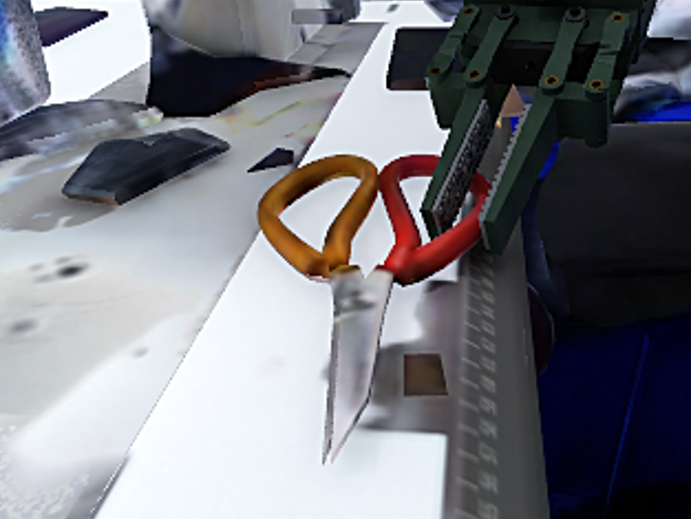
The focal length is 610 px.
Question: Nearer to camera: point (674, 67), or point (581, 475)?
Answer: Point (581, 475), I think.

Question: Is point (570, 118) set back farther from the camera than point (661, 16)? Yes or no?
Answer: no

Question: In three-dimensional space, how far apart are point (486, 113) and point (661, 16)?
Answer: Somewhere around 36 inches.

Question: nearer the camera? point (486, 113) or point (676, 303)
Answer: Looks like point (486, 113).

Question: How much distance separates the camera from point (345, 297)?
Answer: Its depth is about 9 inches.

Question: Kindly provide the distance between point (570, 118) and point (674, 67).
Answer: Roughly 35 inches in a straight line.

